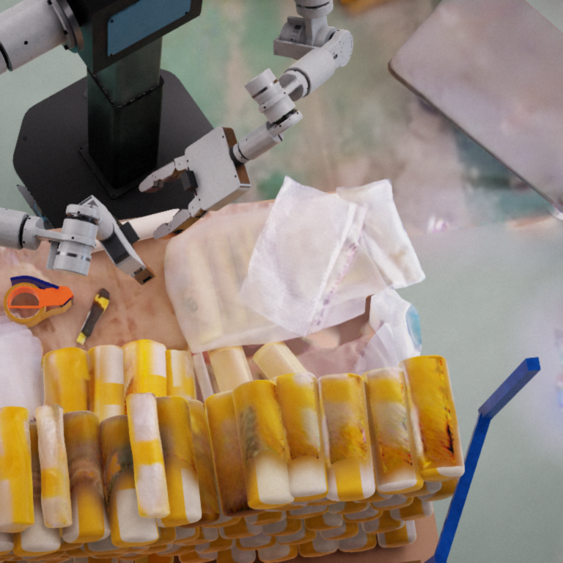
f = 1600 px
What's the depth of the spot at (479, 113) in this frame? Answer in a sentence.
The range from the camera to the spot at (479, 113) is 4.6 metres.
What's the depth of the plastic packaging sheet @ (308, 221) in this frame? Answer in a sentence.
The range from the camera to the plastic packaging sheet @ (308, 221) is 3.7 metres.
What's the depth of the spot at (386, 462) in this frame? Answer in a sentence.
The range from the camera to the spot at (386, 462) is 3.2 metres.
